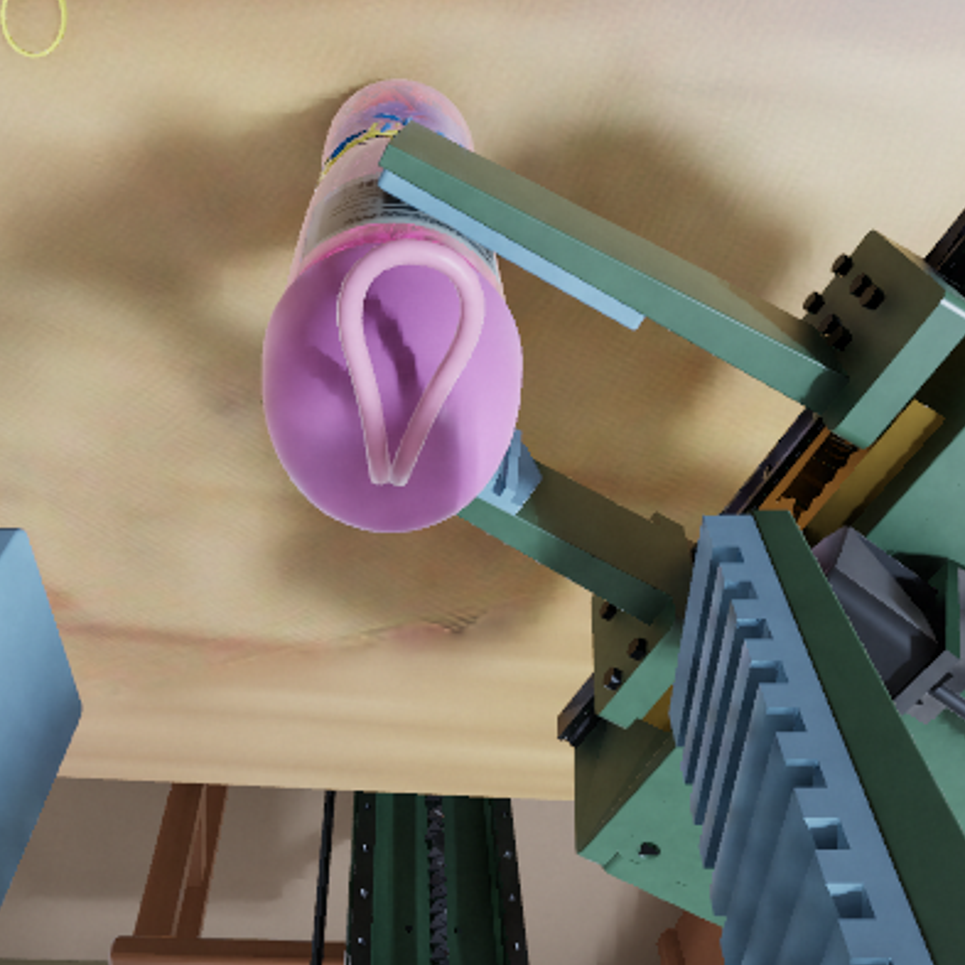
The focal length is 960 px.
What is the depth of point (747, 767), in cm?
6.6
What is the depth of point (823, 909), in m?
0.052
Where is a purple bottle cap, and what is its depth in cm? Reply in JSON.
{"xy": [362, 357], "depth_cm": 10.3}
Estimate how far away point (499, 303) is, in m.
0.132
